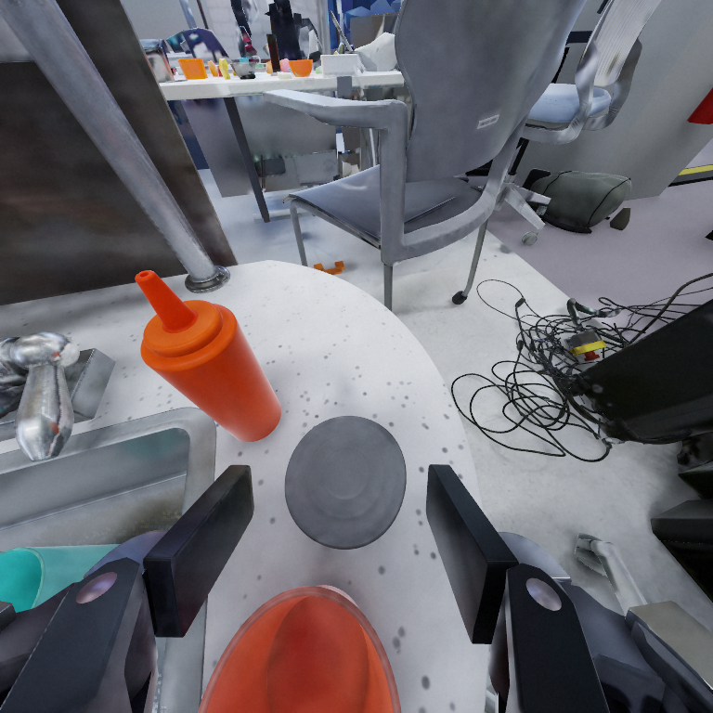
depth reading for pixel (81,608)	38mm
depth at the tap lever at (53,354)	133mm
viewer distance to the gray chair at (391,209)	442mm
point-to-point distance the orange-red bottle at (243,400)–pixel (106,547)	159mm
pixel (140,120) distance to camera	163mm
